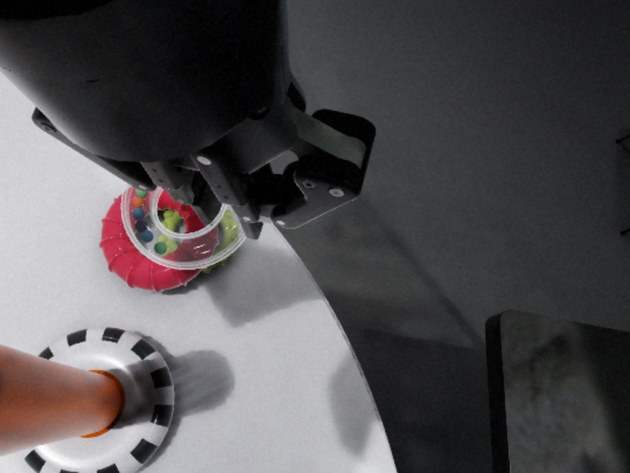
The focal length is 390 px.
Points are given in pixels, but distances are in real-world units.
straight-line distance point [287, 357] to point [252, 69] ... 25.0 cm
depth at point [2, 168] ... 30.8 cm
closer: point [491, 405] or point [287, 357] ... point [287, 357]
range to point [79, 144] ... 10.0 cm
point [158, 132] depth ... 9.2 cm
